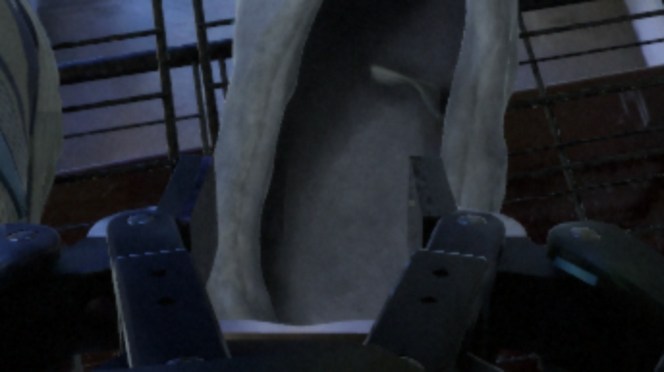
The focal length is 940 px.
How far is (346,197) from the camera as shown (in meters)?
0.308

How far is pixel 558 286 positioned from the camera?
0.511 ft

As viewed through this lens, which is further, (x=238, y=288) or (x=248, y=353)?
(x=238, y=288)

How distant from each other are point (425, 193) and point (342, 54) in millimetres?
159

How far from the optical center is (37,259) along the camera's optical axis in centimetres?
15.4

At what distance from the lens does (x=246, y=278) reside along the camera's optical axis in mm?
282

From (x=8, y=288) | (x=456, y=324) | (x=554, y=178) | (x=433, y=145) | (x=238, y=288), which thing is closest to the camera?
(x=456, y=324)

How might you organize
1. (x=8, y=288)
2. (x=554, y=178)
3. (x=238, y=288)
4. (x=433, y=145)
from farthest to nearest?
(x=554, y=178), (x=433, y=145), (x=238, y=288), (x=8, y=288)

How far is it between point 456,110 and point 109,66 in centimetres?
32.5

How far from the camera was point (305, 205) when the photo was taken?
306 millimetres

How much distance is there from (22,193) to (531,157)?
0.486 metres

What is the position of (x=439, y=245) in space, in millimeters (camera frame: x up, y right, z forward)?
(-10, 17, 153)

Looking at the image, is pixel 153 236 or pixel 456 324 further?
pixel 153 236

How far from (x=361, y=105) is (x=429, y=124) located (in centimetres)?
2.4

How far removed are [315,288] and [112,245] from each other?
14.3cm

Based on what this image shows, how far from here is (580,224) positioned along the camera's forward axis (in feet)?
0.530

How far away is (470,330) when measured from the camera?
0.411ft

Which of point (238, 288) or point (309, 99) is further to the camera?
point (309, 99)

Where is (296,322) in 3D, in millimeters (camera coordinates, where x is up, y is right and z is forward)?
(-42, -11, 286)

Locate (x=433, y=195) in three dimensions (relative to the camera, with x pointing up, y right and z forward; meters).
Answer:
(-0.002, 0.020, 0.182)

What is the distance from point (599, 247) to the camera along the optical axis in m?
0.153

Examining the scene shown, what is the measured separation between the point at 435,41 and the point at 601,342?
19.2 cm

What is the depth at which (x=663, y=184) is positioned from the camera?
0.689 meters
